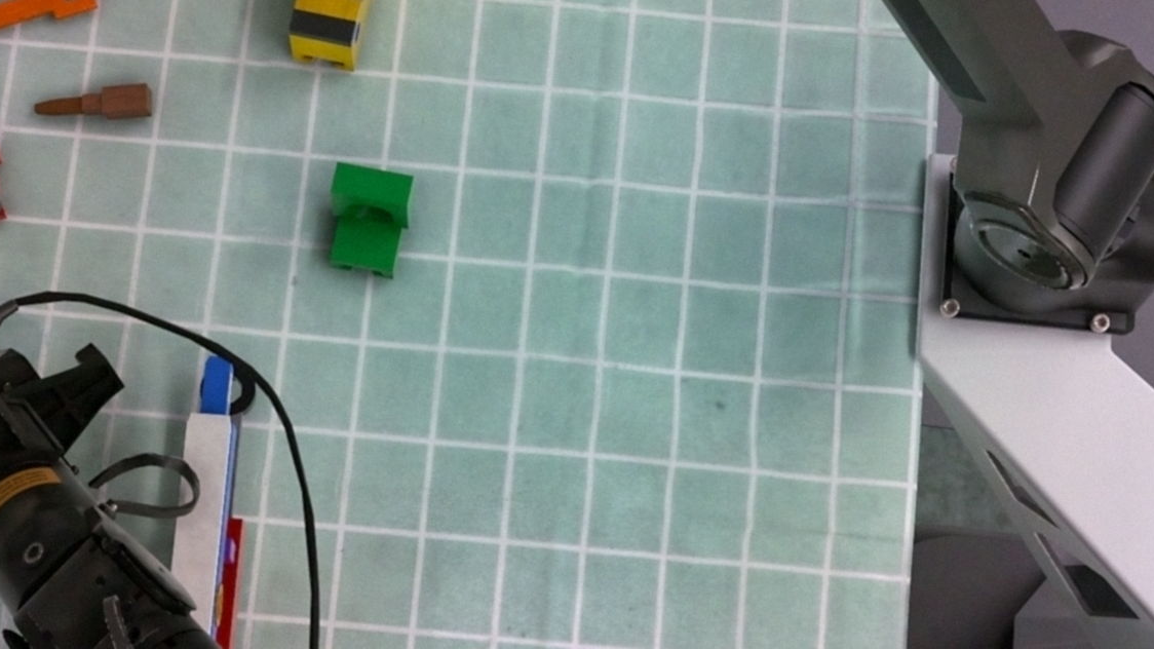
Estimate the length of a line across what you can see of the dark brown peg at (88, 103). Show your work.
Physical span ≈ 6.1 cm
Opposite edges: (33, 108), (151, 99)
Apparent span = √((151 − 33)² + (108 − 99)²) = 118 px
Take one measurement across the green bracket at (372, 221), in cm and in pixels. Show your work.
Physical span ≈ 3.8 cm
Opposite edges: (333, 214), (408, 228)
Apparent span = √((408 − 333)² + (228 − 214)²) = 76 px
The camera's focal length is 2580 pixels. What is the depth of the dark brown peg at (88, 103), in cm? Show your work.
Distance from the camera = focal length × physical span / apparent span = 2580 × 6.1 / 118 = 133.4 cm
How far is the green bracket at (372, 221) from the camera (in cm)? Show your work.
Distance from the camera = focal length × physical span / apparent span = 2580 × 3.8 / 76 = 129.0 cm
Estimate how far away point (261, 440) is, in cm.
126.2
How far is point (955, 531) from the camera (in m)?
1.845
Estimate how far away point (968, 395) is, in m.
1.278
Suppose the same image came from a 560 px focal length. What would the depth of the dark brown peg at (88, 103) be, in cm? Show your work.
Distance from the camera = focal length × physical span / apparent span = 560 × 6.1 / 118 = 28.9 cm
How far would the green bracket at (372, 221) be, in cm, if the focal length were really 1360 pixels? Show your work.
Distance from the camera = focal length × physical span / apparent span = 1360 × 3.8 / 76 = 68.0 cm
